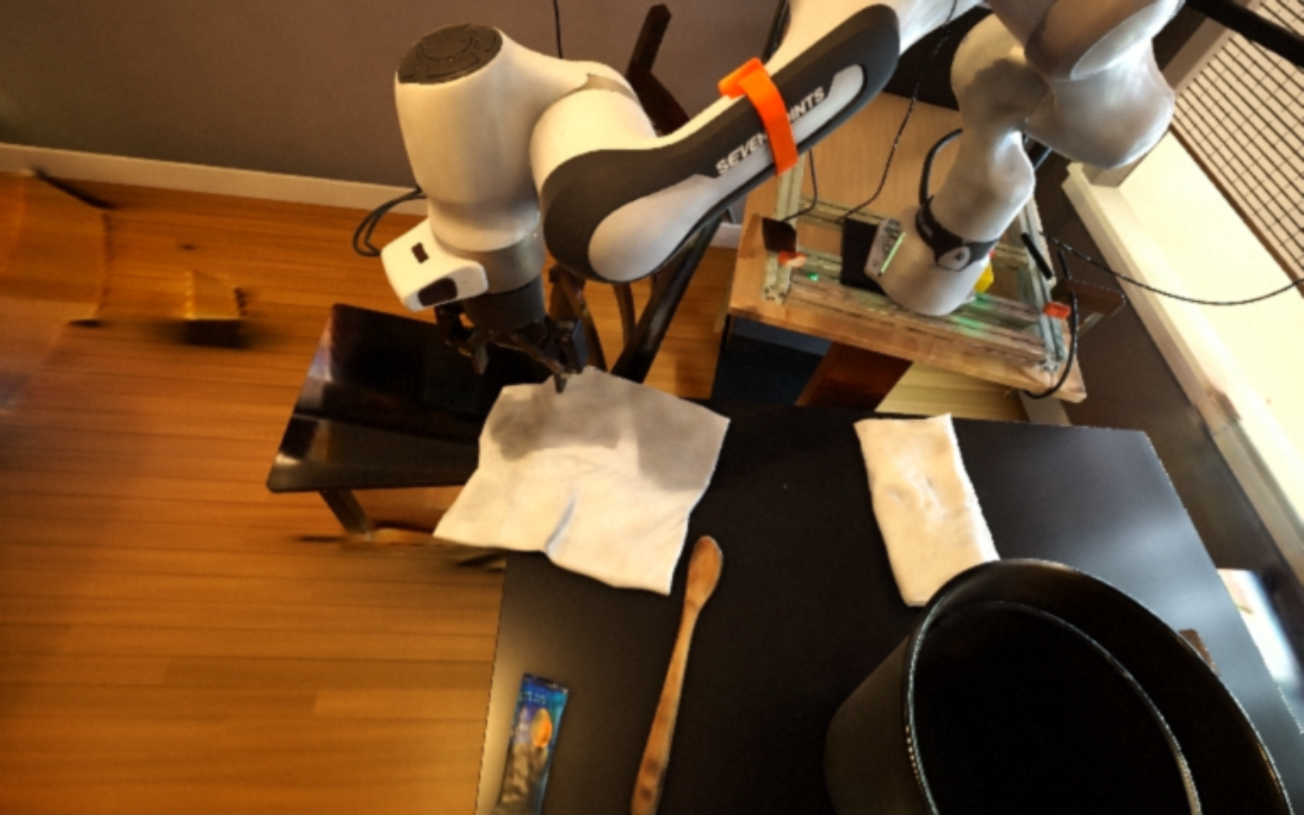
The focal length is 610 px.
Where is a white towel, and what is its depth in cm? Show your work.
Location: (556, 471)
Edge pixels: (479, 439), (689, 513)
Apparent span = √((689 − 479)² + (513 − 439)²) = 223 px
Physical span ≈ 28.4 cm
Distance from the camera = focal length × physical span ÷ apparent span = 610 × 28.4 ÷ 223 = 77.7 cm
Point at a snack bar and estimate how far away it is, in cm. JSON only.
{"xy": [533, 729], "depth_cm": 59.7}
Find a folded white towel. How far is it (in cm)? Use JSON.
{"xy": [939, 513], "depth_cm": 75.2}
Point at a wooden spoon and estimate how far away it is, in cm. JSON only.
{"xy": [710, 569], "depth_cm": 72.1}
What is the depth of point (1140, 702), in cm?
50.0
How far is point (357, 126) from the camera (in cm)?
180.1
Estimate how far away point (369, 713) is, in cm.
124.7
